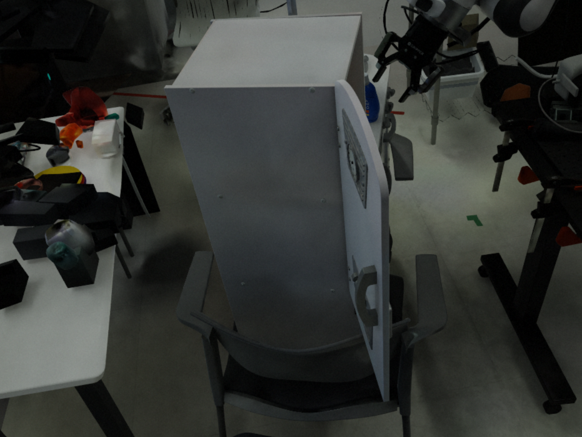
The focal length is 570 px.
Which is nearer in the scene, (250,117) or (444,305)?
(250,117)

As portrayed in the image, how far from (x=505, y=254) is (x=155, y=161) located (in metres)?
1.771

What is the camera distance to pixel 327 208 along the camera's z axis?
102.1cm

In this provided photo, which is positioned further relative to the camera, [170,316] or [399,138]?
[170,316]

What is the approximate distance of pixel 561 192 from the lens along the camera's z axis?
4.546 feet

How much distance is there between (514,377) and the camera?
1855mm

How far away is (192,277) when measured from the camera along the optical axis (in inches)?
56.05

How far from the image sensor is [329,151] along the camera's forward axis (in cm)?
93.4

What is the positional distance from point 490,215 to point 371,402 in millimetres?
1334

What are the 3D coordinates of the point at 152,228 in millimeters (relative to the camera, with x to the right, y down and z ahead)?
(-632, 47, 2592)

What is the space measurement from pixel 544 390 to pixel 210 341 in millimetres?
1086

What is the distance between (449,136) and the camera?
2.868 m

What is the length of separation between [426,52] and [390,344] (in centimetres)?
61.6

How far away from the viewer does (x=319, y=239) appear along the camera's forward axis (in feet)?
3.545

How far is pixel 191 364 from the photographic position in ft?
6.639

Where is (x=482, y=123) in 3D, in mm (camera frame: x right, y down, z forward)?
(973, -484, 2919)

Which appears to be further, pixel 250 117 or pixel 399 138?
pixel 399 138
